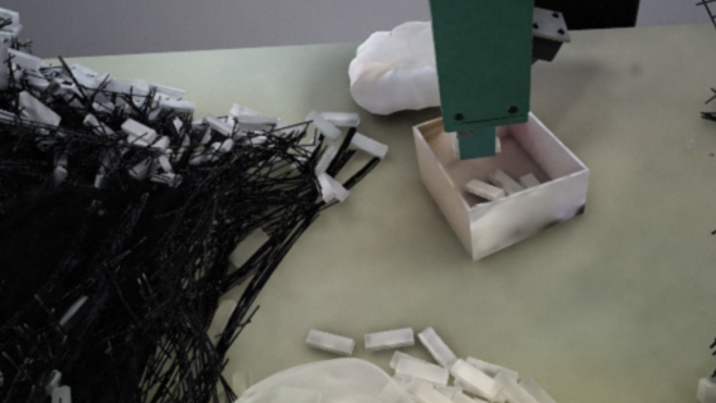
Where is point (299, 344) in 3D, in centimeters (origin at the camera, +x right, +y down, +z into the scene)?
(-4.0, 9.9, 42.8)

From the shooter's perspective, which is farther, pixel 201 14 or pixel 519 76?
pixel 201 14

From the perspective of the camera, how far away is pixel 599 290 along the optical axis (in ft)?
1.351

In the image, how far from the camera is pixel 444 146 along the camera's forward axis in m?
0.483

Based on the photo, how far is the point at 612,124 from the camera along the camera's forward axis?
499 mm

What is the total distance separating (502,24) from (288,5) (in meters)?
1.902

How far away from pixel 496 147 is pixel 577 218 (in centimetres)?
8.0

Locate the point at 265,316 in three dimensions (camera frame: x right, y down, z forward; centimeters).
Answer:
(-6.7, 8.3, 44.8)

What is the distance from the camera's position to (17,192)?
0.504 meters

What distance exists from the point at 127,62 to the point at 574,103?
470 millimetres

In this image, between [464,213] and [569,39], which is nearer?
[569,39]

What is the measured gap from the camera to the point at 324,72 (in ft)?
2.003

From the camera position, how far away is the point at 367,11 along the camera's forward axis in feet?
6.423

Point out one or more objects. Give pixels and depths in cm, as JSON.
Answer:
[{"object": "small white block", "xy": [337, 346], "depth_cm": 41.5}]

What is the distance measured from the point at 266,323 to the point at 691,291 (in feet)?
0.928

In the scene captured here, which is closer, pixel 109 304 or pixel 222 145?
pixel 109 304

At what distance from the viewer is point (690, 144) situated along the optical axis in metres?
0.472

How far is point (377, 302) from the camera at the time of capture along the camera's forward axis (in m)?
0.437
